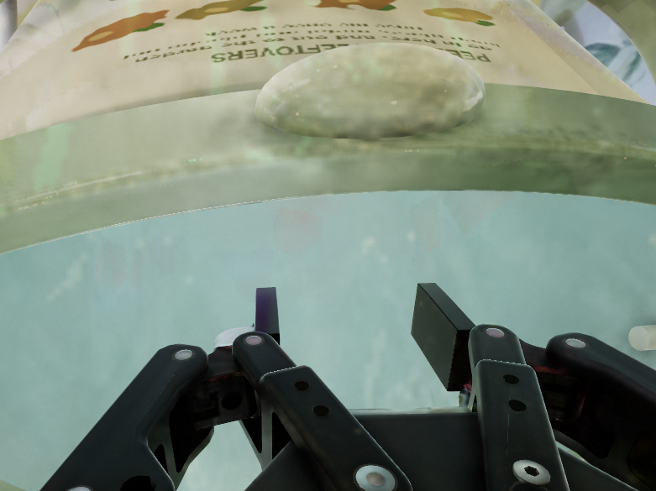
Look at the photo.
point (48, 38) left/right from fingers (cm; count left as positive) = 10
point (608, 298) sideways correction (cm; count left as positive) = -11
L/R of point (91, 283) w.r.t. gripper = left
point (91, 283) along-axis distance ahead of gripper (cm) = 6
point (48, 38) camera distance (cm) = 15
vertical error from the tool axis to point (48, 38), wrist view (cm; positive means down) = -9
